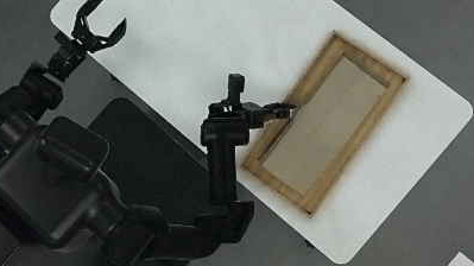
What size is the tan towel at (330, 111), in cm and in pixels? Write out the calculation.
Real size ≈ 41.7 cm
Endpoints: (278, 179), (365, 66)
Apparent size = √((365 − 278)² + (179 − 66)²) = 143 px
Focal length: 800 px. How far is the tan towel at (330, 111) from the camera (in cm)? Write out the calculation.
Depth = focal length × real size ÷ apparent size = 800 × 41.7 ÷ 143 = 233.3 cm
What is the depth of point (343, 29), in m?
2.384
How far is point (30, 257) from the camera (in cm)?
191.6
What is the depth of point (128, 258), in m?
1.855
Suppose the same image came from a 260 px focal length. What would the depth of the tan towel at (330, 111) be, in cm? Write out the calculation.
Depth = focal length × real size ÷ apparent size = 260 × 41.7 ÷ 143 = 75.8 cm
